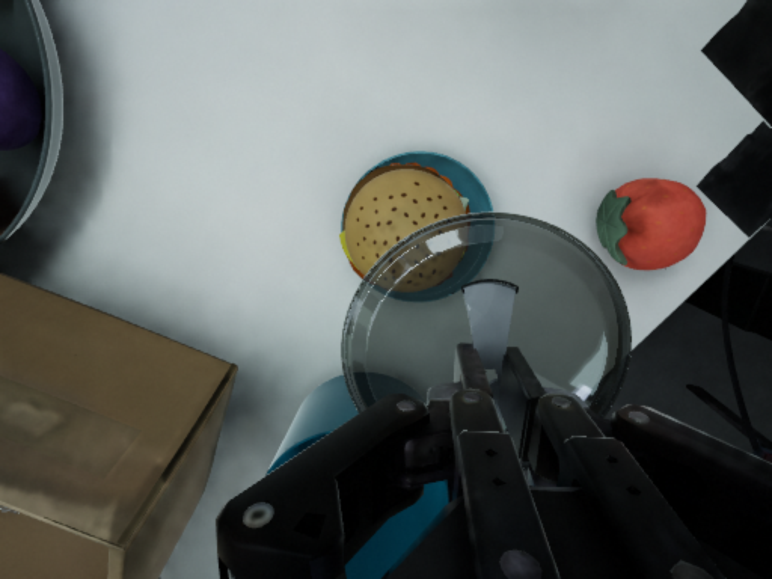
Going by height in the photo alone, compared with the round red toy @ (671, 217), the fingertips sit lower.
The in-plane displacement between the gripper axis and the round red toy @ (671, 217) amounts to 0.11 m to the right and 0.04 m up.
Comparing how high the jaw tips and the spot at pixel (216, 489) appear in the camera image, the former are higher.
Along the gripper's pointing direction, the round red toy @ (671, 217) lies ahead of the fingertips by 0.09 m.
